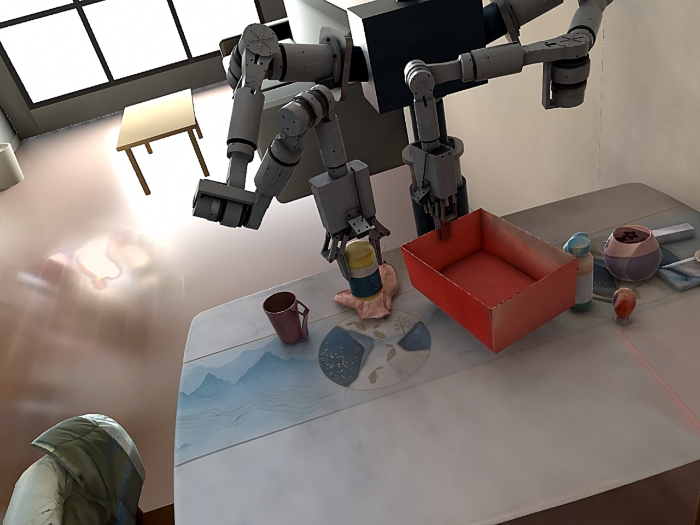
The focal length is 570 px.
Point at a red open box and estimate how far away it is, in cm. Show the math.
Position in the image: (523, 278)
Edge pixels: (451, 318), (524, 230)
Apparent span = sqrt((524 - 451)^2 + (318 - 230)^2) = 114 px
Real span ≈ 23.2 cm
Depth = focal length * real span / apparent span = 570 * 23.2 / 114 = 116.0 cm
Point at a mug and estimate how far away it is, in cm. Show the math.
Position in the image: (279, 308)
Edge pixels: (276, 292), (303, 341)
Apparent span = sqrt((303 - 276)^2 + (341 - 292)^2) = 56 px
Real span ≈ 12.5 cm
Depth = focal length * real span / apparent span = 570 * 12.5 / 56 = 127.2 cm
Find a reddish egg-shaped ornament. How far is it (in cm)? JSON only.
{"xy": [626, 302], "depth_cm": 107.8}
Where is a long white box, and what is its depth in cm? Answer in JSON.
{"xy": [678, 231], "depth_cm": 127.8}
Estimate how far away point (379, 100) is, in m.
1.327
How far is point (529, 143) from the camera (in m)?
2.051
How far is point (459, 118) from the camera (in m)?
2.616
